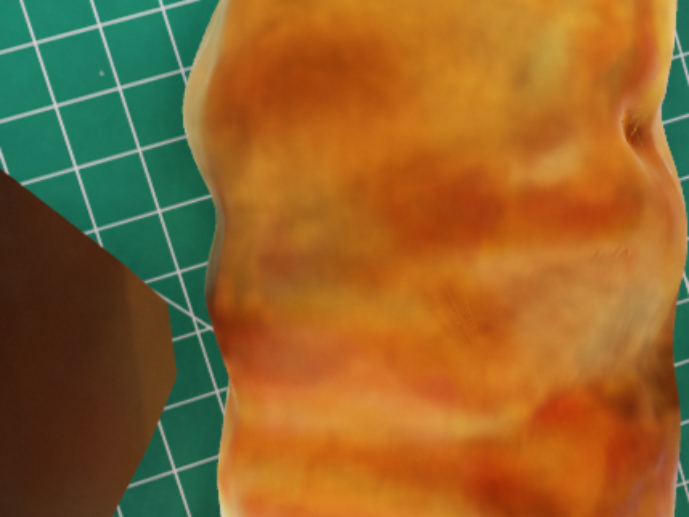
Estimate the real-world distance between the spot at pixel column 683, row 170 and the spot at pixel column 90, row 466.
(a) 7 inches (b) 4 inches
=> b
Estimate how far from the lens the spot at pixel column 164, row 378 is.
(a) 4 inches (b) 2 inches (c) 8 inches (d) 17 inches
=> a
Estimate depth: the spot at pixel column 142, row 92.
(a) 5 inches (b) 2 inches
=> a
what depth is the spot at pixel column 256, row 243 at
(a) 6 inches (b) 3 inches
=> b
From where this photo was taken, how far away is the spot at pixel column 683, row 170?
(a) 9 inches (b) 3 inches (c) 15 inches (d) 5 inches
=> d
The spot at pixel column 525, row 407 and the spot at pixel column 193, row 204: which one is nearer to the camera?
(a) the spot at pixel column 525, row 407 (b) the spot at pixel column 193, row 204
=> a
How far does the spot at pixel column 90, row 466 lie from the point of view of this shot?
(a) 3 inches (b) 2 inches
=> a
